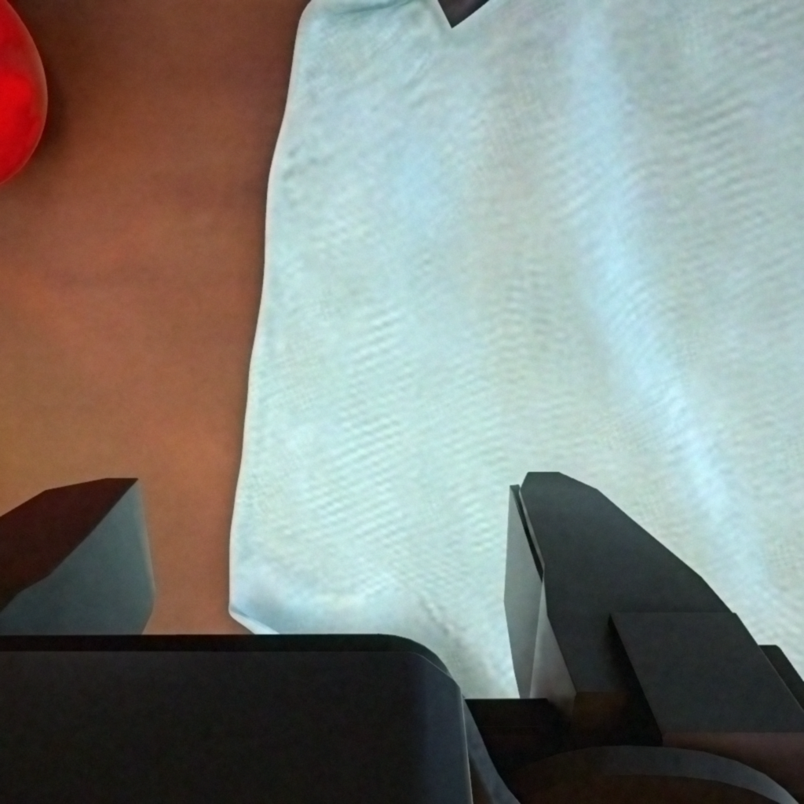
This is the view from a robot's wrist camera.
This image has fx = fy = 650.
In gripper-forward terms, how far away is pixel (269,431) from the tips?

5.6 cm

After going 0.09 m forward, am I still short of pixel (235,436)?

No

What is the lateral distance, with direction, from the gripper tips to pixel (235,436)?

Left by 3.0 cm

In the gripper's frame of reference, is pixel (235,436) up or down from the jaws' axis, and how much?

Down by 1.7 cm

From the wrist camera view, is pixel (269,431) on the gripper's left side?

Yes

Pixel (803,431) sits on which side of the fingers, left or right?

Right

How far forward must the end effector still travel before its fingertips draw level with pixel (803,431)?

4.8 cm

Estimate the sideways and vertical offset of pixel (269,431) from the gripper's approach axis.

Left by 2.0 cm / down by 1.4 cm

